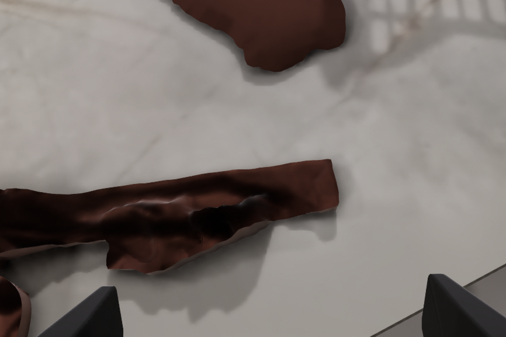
The TCP must translate sideways to align with the surface at x=353, y=103, by two inches right.
The TCP must translate sideways to align with the surface at x=434, y=221, by four inches right.
To be level with the surface at x=353, y=103, the gripper must still advance ten inches.
